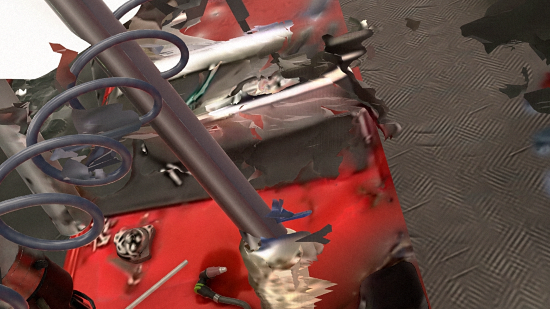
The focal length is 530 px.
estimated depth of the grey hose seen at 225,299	79.3 cm.
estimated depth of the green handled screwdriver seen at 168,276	80.6 cm.
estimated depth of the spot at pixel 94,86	40.8 cm.
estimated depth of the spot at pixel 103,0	46.1 cm.
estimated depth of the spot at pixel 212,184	56.4 cm.
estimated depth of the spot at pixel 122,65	47.2 cm.
